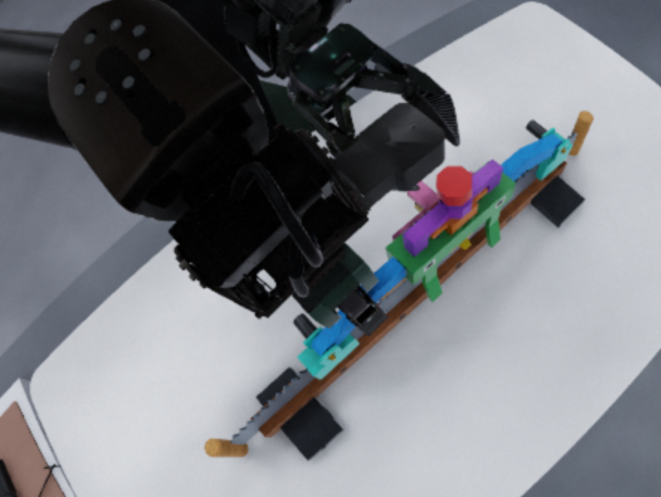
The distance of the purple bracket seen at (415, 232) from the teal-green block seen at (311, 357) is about 0.183 m.
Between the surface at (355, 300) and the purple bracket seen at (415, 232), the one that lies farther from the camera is the purple bracket seen at (415, 232).
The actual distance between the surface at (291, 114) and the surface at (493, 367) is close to 1.053 m.
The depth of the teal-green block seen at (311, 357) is 0.521 m.
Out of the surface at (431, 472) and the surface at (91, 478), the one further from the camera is the surface at (91, 478).
